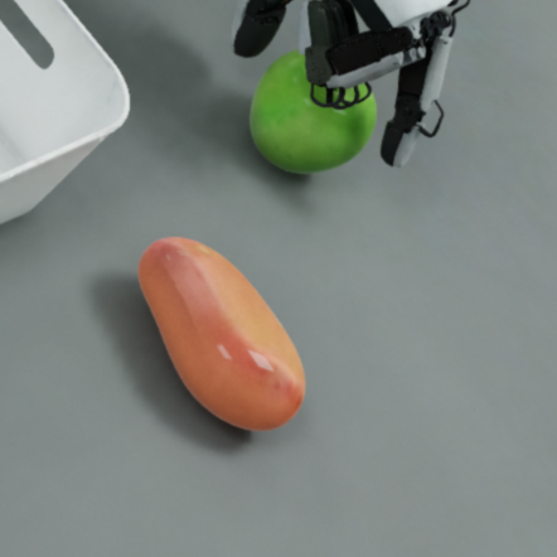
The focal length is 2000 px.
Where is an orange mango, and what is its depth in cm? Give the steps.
Position in the image: (240, 353)
Opposite edges: (156, 240), (280, 426)
Size in the image = sqrt((280 - 156)^2 + (426 - 240)^2) = 224 px
True size ≈ 12.6 cm
Depth = focal length * true size / size in the image = 2000 * 12.6 / 224 = 112.5 cm
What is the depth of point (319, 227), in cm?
131.6
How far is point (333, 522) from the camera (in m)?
1.15
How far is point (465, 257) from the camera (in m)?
1.40
